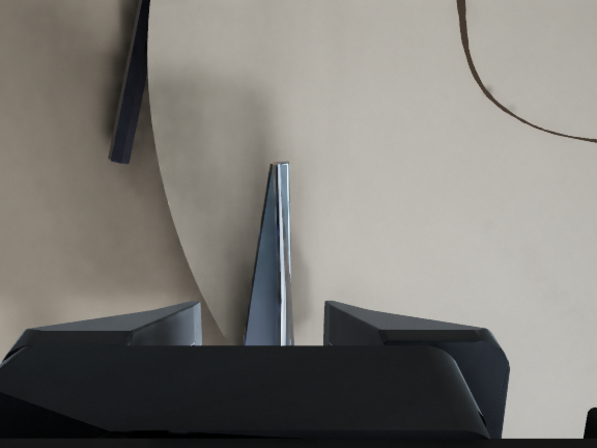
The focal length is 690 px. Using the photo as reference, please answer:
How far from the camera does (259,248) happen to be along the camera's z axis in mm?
186

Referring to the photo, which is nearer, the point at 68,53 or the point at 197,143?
the point at 197,143

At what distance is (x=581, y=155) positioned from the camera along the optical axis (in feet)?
0.641

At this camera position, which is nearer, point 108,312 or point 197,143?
point 197,143

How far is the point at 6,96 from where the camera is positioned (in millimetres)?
219

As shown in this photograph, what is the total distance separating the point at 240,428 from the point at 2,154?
166 mm

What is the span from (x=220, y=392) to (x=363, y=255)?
106mm

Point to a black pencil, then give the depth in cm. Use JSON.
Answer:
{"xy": [134, 86], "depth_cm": 21.3}

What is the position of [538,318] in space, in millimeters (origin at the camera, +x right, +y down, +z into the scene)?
(69, 27, 202)

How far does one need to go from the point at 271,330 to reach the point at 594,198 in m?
0.098

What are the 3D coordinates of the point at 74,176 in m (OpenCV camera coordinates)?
(-0.073, -0.015, 0.223)

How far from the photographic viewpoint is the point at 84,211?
0.225 meters

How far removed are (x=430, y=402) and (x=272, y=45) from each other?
12.4 centimetres

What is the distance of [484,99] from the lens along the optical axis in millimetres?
193

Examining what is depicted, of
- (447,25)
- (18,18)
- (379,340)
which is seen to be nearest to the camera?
(379,340)

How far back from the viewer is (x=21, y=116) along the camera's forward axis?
0.723 feet

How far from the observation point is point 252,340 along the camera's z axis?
0.195 metres

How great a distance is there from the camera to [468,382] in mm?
111
